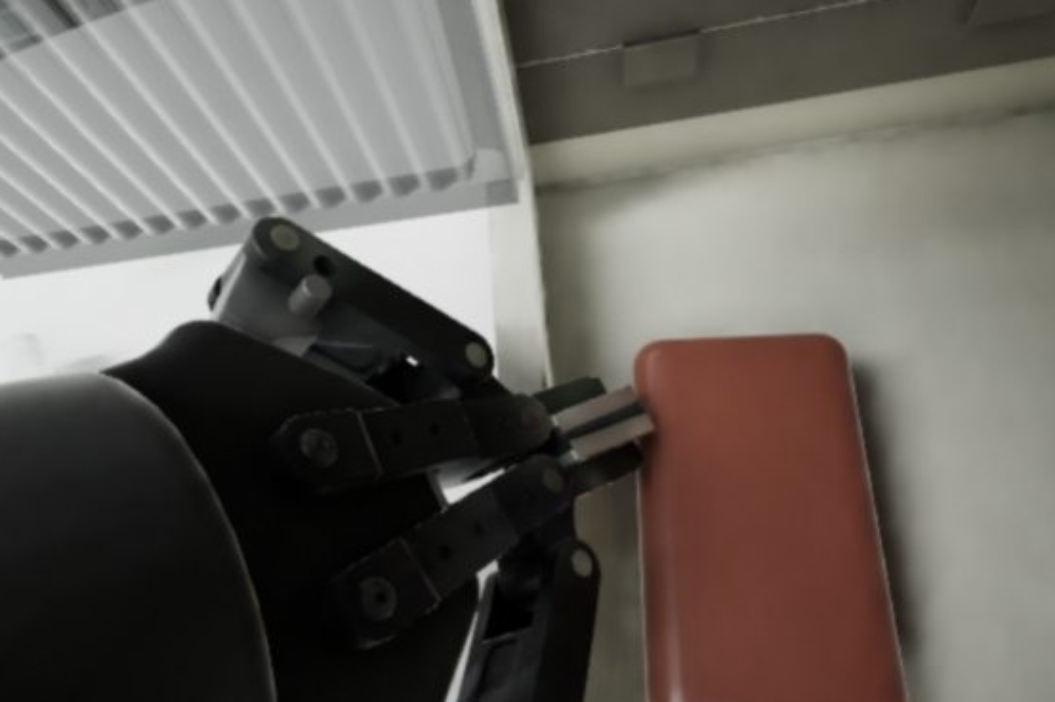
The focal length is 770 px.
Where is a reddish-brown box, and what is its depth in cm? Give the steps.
Position in the image: (756, 596)
Edge pixels: (639, 552), (881, 541)
Size in the image = √((881 - 639)² + (552 - 541)²) = 242 px
True size ≈ 5.4 cm
Depth = focal length × true size / size in the image = 770 × 5.4 / 242 = 17.2 cm
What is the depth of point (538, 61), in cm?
22.8
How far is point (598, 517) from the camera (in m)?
0.226
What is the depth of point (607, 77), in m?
0.233
